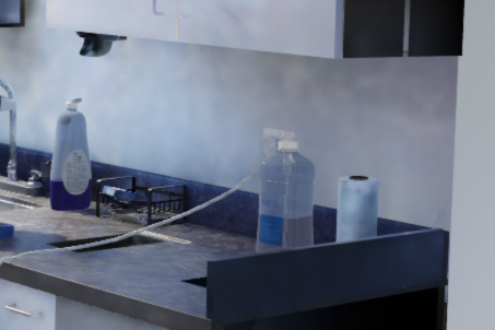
Quick one: depth of the blue plastic lid at pixel <3, 228>? In feet, please. A rough figure will do. 12
Please identify which of the sponge caddy at pixel <157, 210> and the paper towel roll at pixel <358, 195> is nearest the camera. paper towel roll
